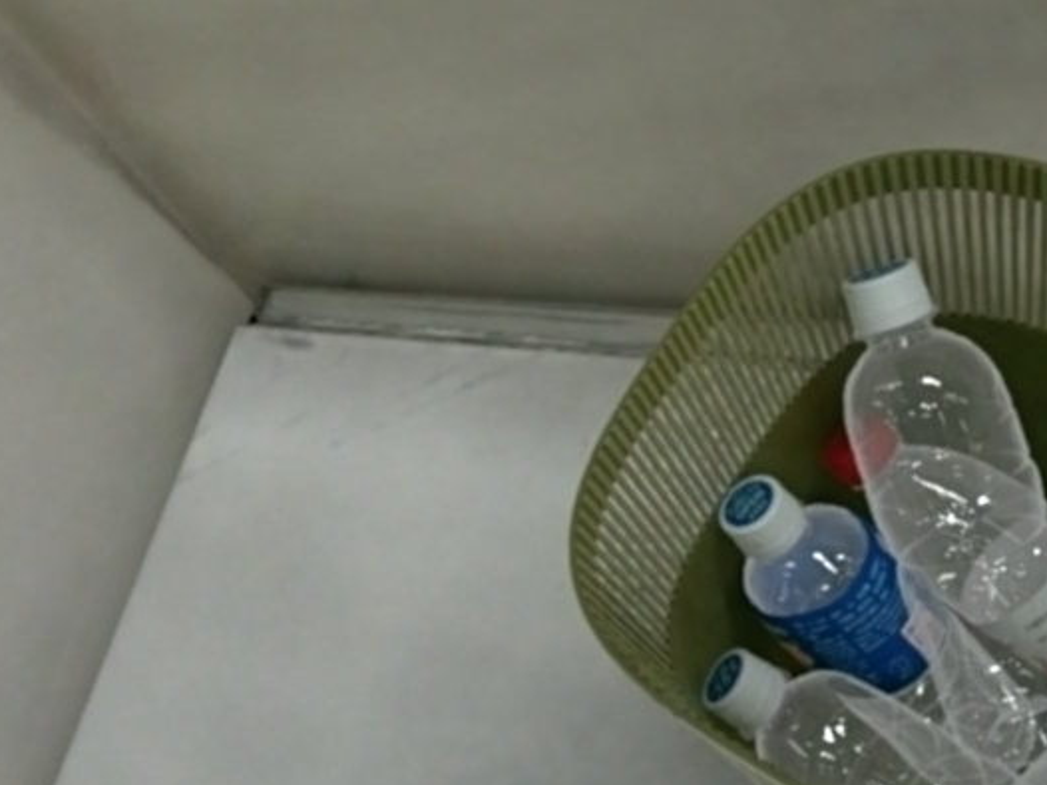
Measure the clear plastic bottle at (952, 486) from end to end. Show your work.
Actual size: about 19.2 cm
Edges: (894, 311), (1044, 761)
Apparent size = sqrt((1044 - 894)^2 + (761 - 311)^2) = 474 px
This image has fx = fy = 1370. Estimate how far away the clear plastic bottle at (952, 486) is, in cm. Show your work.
Depth = focal length * actual size / apparent size = 1370 * 19.2 / 474 = 55.5 cm
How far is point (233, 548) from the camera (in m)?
0.928
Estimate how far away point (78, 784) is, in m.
0.892
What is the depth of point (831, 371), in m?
0.602
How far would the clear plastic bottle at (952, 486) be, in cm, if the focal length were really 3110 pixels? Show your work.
Depth = focal length * actual size / apparent size = 3110 * 19.2 / 474 = 126.0 cm
